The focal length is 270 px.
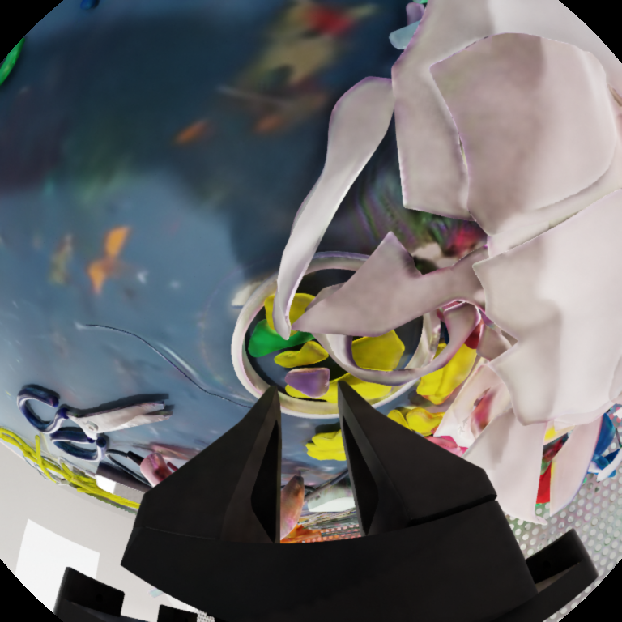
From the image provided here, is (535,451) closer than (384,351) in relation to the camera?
Yes

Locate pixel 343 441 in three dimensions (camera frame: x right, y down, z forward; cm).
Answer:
(1.3, 5.3, 10.1)

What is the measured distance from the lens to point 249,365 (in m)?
0.123

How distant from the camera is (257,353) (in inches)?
4.31

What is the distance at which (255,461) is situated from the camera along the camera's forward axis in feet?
0.205

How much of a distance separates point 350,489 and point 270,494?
0.162m

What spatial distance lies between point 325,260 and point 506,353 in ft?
0.211

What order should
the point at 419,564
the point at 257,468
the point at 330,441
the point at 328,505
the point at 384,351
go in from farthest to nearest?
the point at 328,505 → the point at 330,441 → the point at 384,351 → the point at 257,468 → the point at 419,564

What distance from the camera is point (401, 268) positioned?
0.060m

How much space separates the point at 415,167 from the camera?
0.160 feet

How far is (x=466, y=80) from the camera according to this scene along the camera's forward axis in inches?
0.95

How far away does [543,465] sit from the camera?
151mm

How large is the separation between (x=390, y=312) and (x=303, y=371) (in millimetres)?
52

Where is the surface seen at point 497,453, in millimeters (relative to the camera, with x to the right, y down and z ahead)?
(69, 53, 75)

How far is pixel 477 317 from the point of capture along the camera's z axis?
83mm

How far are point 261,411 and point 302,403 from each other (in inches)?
2.37

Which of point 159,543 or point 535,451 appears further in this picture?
point 535,451
